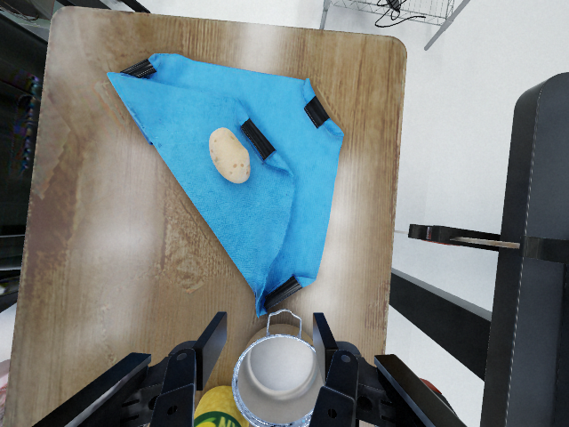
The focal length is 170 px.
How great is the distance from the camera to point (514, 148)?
164 mm

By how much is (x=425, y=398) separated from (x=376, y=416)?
24 mm

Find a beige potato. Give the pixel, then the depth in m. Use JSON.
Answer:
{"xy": [238, 172], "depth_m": 0.175}

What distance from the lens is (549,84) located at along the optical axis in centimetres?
15.2

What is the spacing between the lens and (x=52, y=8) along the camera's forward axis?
0.930 meters

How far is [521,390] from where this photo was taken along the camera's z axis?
14.4 centimetres

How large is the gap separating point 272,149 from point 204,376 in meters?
0.197

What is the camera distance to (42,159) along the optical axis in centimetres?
21.1

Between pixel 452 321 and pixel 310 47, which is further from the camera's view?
pixel 452 321

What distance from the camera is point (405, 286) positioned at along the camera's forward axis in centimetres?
36.4

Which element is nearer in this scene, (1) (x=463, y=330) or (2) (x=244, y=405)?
(2) (x=244, y=405)

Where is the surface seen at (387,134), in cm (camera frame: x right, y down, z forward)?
(12.8, -9.8, 21.5)

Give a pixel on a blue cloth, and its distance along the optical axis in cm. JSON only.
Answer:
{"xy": [178, 93], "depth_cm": 20.6}

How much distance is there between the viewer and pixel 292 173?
209 mm

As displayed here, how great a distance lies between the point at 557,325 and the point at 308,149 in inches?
10.71

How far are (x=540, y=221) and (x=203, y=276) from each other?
0.332 metres

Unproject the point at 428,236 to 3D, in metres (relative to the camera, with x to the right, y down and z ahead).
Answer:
(0.176, 0.028, 0.210)

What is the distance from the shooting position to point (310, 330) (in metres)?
0.209
